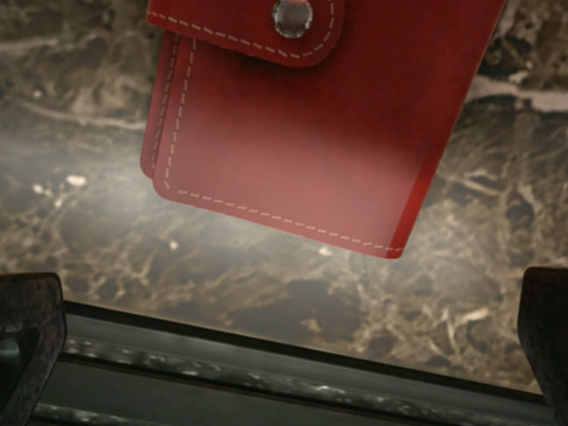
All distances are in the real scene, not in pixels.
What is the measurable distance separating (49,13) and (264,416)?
145 mm

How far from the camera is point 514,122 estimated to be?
0.13 metres

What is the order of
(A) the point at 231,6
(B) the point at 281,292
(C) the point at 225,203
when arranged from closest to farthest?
(A) the point at 231,6 → (C) the point at 225,203 → (B) the point at 281,292

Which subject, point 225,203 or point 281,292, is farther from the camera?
point 281,292

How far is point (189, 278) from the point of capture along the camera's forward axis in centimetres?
14.7

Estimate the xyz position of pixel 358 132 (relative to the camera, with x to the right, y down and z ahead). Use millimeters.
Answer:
(18, -20, 113)

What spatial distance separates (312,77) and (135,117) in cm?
5.3

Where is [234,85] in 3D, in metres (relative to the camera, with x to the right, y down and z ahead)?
(-0.012, -0.031, 0.111)

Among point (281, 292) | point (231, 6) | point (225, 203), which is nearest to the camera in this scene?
point (231, 6)

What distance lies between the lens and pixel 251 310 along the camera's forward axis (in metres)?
0.15

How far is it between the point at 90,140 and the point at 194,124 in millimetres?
37

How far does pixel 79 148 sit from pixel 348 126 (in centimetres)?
7.7

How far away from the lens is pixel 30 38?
4.79 inches

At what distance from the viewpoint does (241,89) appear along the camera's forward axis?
0.365 feet

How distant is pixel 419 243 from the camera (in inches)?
5.68

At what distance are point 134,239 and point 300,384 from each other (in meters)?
0.08

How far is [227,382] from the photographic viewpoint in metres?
0.17

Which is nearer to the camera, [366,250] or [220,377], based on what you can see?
[366,250]

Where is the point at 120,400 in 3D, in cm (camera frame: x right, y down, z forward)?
(-5.8, 6.6, 16.4)

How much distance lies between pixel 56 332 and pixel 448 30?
10.4 centimetres

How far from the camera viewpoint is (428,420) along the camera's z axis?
0.568 feet

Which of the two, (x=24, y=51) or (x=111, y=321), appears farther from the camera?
(x=111, y=321)

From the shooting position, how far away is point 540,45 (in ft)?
0.41
